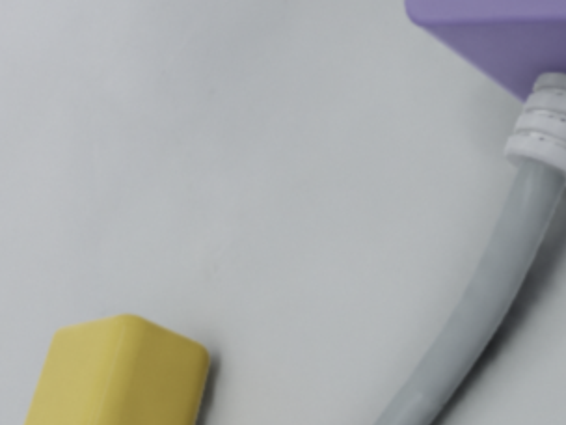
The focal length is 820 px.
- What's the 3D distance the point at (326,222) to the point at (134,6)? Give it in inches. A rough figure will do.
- 9 inches
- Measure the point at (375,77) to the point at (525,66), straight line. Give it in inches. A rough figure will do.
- 3 inches
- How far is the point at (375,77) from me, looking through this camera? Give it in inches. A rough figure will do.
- 7 inches
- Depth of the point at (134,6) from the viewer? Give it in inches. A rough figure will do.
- 14 inches
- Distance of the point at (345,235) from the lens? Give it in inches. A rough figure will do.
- 7 inches
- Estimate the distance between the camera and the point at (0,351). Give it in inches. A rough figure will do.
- 12 inches
